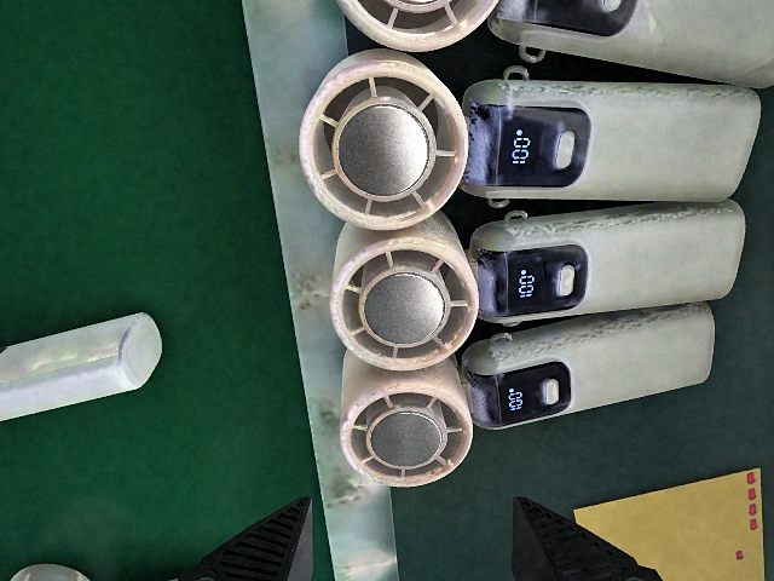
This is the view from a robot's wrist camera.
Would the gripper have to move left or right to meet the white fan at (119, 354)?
Left, I think.
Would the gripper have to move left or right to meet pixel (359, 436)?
Left, I think.
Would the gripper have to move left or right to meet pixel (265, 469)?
Left, I think.
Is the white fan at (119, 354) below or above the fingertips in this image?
In the image, the white fan at (119, 354) is above the fingertips.
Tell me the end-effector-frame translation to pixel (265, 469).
Move the gripper 7.8cm left, 3.1cm down and 12.0cm forward.
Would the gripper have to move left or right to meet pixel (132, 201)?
Left, I think.
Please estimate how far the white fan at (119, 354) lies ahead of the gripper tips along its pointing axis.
4.7cm along the approach axis.
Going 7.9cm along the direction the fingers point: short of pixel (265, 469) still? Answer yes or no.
yes
